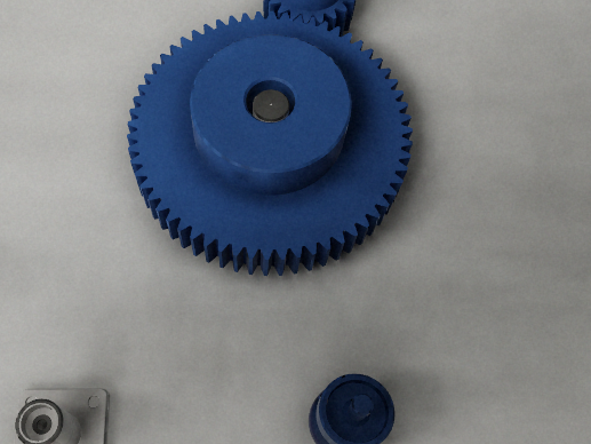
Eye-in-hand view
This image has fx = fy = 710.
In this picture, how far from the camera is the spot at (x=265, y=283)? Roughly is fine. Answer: Approx. 15 cm.
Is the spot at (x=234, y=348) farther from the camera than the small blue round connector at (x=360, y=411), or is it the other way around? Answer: The spot at (x=234, y=348).
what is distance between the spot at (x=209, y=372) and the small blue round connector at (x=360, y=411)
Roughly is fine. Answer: Approx. 4 cm.
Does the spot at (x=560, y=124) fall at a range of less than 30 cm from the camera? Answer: Yes.
